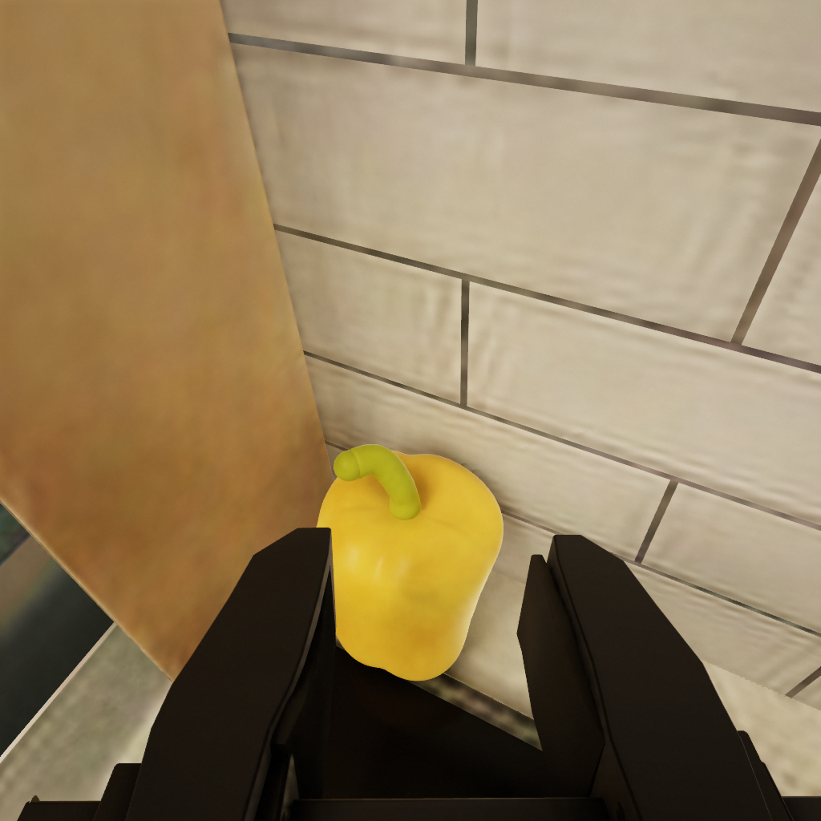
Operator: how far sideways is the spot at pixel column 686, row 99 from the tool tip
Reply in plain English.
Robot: Laterally, the spot at pixel column 686, row 99 lies away from the gripper tips by 33 mm to the right.
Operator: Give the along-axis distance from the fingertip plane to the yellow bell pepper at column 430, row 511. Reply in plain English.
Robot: Along where the gripper points, the separation between its tips and the yellow bell pepper at column 430, row 511 is 40 mm.
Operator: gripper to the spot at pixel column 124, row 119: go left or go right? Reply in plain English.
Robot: To grasp the spot at pixel column 124, row 119, the jaws have to slide left.
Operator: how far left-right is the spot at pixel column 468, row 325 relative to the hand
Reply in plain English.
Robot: Centering the tool tip on the spot at pixel column 468, row 325 calls for a sideways translation of 9 mm to the right.
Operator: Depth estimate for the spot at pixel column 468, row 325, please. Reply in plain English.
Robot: The distance from the camera to the spot at pixel column 468, row 325 is 130 mm.
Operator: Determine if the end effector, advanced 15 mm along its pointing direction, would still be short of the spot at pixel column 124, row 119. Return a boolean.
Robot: True
